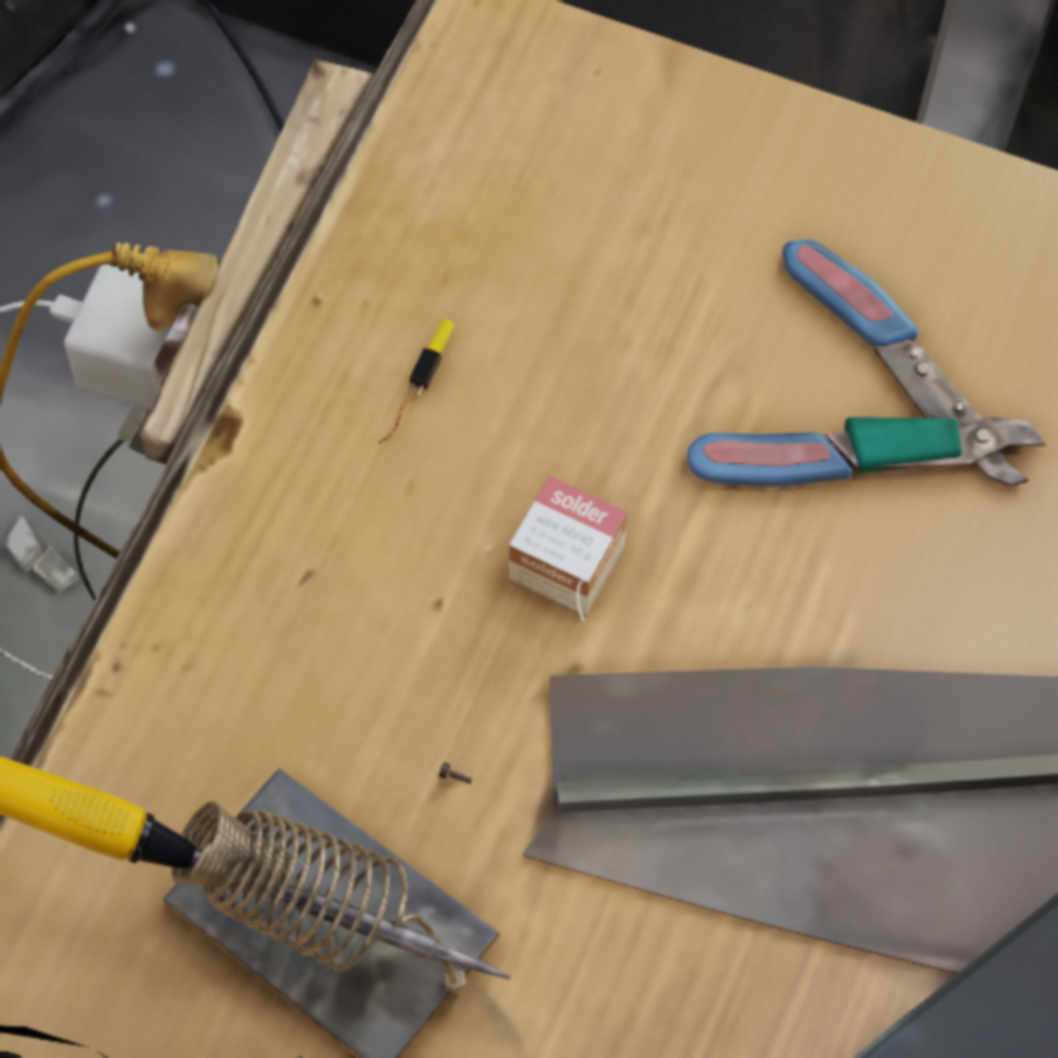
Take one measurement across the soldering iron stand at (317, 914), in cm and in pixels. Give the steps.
Actual span ≈ 6.9 cm
Opposite edges: (266, 984), (375, 839)
Apparent span = √((375 - 266)² + (984 - 839)²) = 181 px
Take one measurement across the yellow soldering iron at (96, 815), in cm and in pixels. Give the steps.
Actual span ≈ 2.0 cm
Opposite edges: (85, 847), (105, 793)
Apparent span = √((105 - 85)² + (847 - 793)²) = 58 px
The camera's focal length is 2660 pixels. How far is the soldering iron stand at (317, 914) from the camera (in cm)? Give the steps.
Distance = focal length · actual span / apparent span = 2660 · 6.9 / 181 = 101.4 cm
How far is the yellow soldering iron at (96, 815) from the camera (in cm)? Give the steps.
Distance = focal length · actual span / apparent span = 2660 · 2.0 / 58 = 91.7 cm
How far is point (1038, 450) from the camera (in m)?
1.106
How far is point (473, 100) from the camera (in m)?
1.181
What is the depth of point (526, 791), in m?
1.038
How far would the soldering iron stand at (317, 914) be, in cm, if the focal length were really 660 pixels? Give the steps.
Distance = focal length · actual span / apparent span = 660 · 6.9 / 181 = 25.2 cm
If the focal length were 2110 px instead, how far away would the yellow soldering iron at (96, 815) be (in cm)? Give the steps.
Distance = focal length · actual span / apparent span = 2110 · 2.0 / 58 = 72.8 cm
